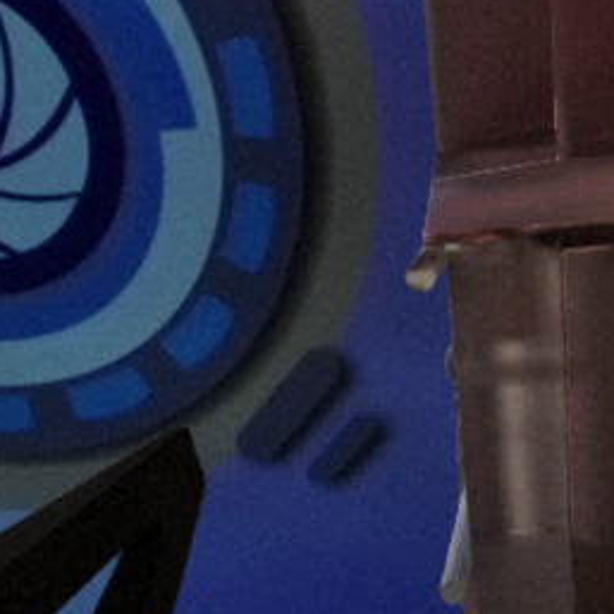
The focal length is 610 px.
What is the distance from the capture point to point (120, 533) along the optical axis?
0.320ft

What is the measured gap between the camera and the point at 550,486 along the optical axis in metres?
0.11

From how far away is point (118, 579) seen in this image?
0.350 ft

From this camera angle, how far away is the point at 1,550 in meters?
0.08

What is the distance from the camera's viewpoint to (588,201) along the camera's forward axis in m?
0.11

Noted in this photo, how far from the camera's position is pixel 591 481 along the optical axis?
0.11 m

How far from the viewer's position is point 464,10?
230 millimetres

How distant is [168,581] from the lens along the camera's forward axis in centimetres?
11.0

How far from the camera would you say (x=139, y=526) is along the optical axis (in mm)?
102
